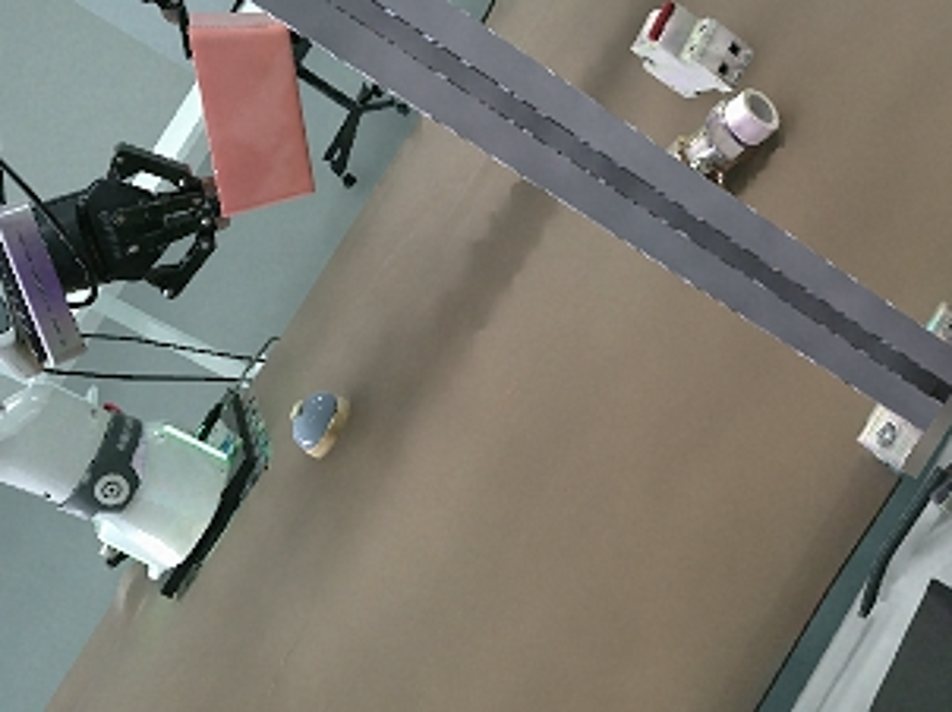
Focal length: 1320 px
**I'm about to grab the pink box. How wide is it, in meters? Tell me briefly.**
Around 0.069 m, I'd say.

**how far away is the pink box from the camera in this shot
Answer in meters. Tell me briefly.**
Maybe 0.993 m.

**Is the white circuit breaker small enough across to fit a 0.04 m opening?**
No.

**Along its longest axis, how long is the pink box, in meters? Tell me briefly.**
0.148 m, roughly.

**Estimate, in the real 3D scene, the distance from the white circuit breaker at pixel (676, 55) to the pink box at pixel (263, 143). Answer in meters. Tell me briefly.**
I'd say 0.316 m.

**Let me know the depth of the white circuit breaker. Answer in meters. Tell me briefly.**
Looks like 0.973 m.

